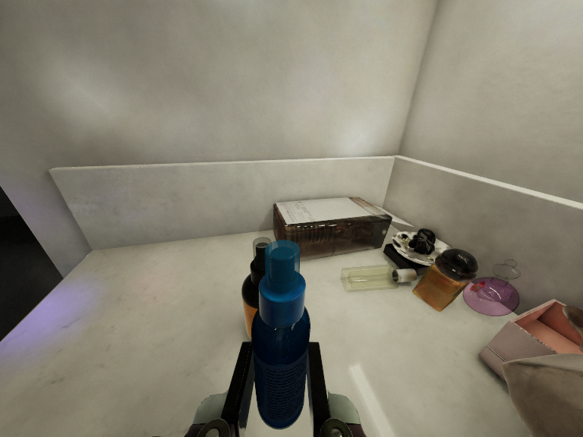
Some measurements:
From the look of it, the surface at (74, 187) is 324 millimetres from the camera.
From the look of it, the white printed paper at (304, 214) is 369 millimetres from the camera.
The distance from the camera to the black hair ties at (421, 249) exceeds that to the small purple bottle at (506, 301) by 71 millimetres.
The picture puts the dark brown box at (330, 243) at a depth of 350 millimetres.
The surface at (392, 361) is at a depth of 218 millimetres.
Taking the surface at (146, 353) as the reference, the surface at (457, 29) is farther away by 107 millimetres.
